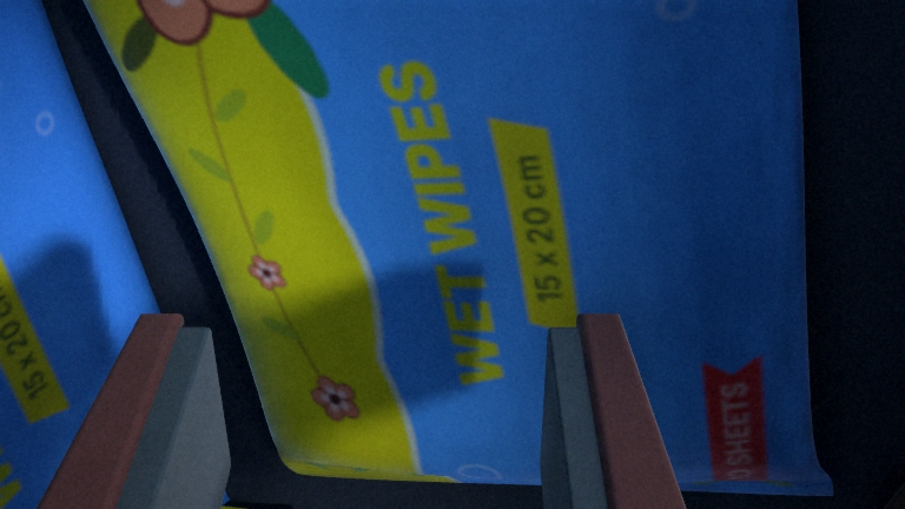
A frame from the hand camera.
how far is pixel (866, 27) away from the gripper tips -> Approx. 66 mm
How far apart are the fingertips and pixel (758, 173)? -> Approx. 48 mm
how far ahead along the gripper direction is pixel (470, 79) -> Approx. 22 mm
